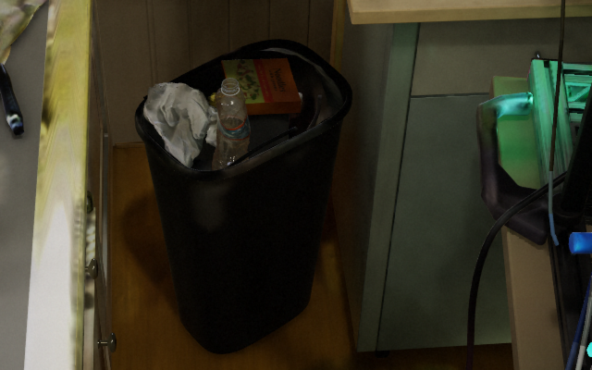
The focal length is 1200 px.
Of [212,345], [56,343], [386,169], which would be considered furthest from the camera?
[212,345]

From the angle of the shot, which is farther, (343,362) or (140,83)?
(140,83)

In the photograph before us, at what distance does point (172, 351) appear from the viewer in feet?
7.627

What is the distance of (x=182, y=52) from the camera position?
8.308ft

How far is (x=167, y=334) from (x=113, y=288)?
164mm

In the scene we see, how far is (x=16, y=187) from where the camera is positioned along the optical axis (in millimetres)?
1373

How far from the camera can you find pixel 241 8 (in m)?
2.464

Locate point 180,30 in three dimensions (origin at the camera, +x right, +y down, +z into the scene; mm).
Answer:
(-239, -319, 2490)

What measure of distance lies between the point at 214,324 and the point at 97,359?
1.562ft

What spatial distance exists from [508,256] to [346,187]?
0.867m

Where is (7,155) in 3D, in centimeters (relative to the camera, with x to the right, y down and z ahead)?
(-33.8, -3.4, 140.8)

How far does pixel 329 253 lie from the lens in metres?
2.509

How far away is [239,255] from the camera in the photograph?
6.858 ft

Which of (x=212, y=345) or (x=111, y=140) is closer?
(x=212, y=345)

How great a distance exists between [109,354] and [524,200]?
43.57 inches

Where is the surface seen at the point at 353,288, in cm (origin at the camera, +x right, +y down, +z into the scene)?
(10.6, 19.0, 221.2)

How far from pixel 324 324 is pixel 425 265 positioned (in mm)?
398

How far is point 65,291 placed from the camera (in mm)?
1261

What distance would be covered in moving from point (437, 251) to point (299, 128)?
13.45 inches

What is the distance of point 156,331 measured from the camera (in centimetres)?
235.7

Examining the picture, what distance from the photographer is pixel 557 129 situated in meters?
1.510

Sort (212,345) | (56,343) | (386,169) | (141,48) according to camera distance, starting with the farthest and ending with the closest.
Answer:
(141,48) → (212,345) → (386,169) → (56,343)

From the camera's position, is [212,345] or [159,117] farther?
[212,345]
